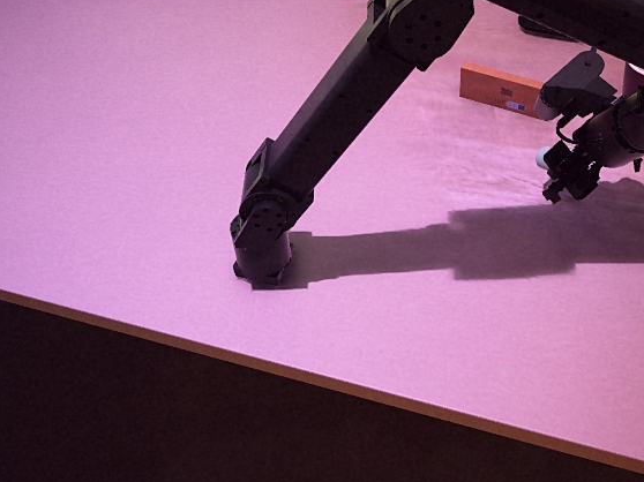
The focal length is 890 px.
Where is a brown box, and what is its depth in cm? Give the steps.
Location: (518, 99)
Edge pixels: (497, 107), (507, 72)
Size in pixels = sqrt((507 - 497)^2 + (107 - 72)^2) = 36 px
Actual size: about 4.9 cm
Depth = focal length * actual size / size in pixels = 890 * 4.9 / 36 = 121.1 cm
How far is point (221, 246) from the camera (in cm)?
102.8
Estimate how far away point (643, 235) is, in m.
0.980
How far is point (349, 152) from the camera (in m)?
1.113
